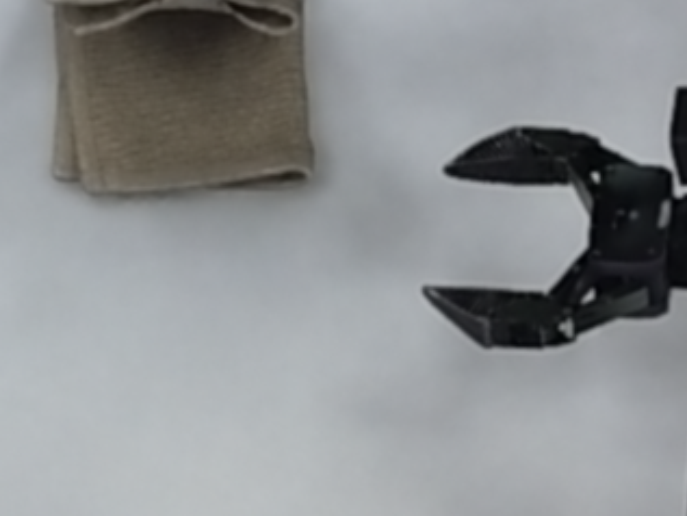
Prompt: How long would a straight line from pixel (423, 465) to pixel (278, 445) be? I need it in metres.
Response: Best guess: 0.09 m.

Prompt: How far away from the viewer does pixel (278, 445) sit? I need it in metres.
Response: 4.22 m or so.

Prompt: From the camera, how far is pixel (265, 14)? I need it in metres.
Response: 4.36 m, roughly.

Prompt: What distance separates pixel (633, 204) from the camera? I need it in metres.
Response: Pixel (633, 204) sits about 4.13 m away.

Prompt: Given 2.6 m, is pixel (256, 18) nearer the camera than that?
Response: No

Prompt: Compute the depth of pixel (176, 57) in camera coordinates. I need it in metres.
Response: Depth: 4.48 m.

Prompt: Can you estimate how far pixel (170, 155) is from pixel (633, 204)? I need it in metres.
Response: 0.40 m or so.

